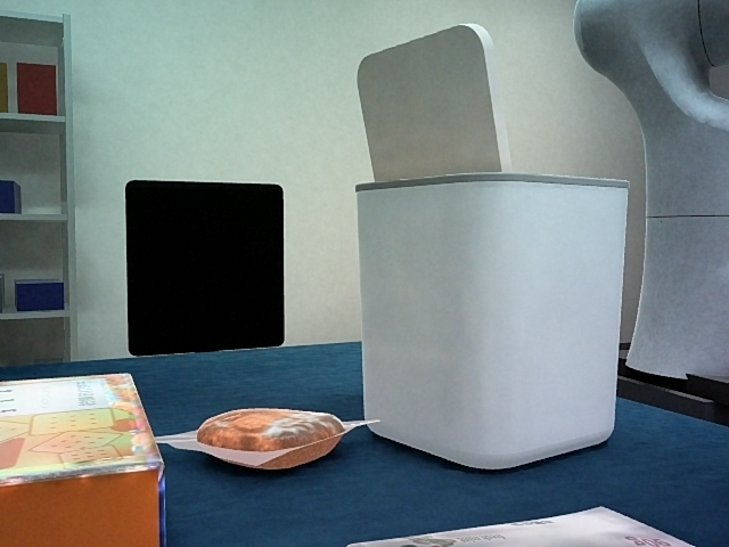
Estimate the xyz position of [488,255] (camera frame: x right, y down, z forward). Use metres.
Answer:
(0.067, -0.010, 0.397)

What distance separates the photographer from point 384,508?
35.9cm

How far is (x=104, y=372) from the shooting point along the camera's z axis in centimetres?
72.4

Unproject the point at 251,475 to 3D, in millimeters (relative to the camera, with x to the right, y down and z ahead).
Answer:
(-63, 113, 409)

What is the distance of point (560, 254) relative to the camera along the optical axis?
0.419 metres

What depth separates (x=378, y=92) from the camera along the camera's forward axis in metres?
0.468

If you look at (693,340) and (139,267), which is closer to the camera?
(693,340)

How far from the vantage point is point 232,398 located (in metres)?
0.605

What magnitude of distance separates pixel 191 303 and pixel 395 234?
4.776 ft

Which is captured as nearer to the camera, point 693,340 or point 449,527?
point 449,527

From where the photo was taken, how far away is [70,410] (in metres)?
0.372

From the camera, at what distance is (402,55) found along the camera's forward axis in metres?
0.441

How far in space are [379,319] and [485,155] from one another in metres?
0.125

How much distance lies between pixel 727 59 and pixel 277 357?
0.528 metres

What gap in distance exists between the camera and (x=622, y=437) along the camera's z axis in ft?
1.597

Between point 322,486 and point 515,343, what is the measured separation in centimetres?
13.0

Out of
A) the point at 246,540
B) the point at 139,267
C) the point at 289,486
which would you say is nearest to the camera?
the point at 246,540
